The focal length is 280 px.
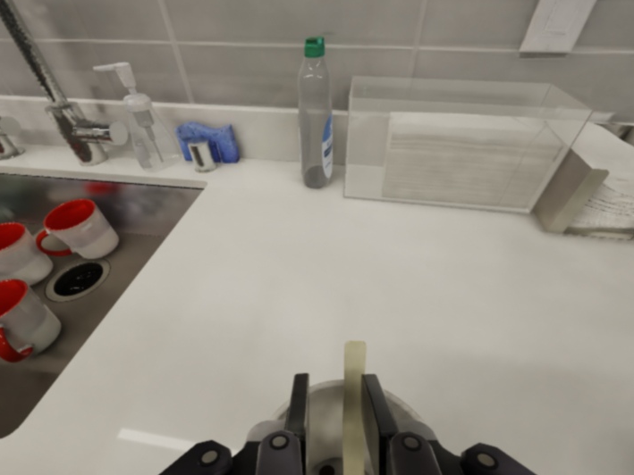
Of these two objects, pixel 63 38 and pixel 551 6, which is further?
pixel 63 38

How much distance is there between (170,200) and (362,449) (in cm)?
58.0

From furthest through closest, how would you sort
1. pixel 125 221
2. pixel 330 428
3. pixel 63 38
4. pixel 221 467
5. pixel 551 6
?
pixel 125 221 > pixel 63 38 > pixel 551 6 > pixel 330 428 > pixel 221 467

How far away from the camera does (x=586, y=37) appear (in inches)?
15.57

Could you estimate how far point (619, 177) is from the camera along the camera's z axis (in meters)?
0.383

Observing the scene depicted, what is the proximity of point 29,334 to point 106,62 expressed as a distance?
48.5 centimetres

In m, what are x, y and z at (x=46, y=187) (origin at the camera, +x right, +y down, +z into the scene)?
(-0.583, -0.110, 0.611)

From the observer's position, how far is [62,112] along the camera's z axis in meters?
0.512

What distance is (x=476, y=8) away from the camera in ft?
1.287

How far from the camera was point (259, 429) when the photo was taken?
9.7cm

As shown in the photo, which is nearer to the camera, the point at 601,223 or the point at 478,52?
the point at 601,223

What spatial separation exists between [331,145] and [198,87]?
27.8cm

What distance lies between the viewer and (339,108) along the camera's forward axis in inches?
20.29

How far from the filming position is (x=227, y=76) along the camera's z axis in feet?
1.659

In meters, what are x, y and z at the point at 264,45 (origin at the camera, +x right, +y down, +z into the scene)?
(-0.088, -0.321, 0.463)

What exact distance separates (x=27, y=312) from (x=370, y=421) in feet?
1.879

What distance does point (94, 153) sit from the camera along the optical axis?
22.65 inches
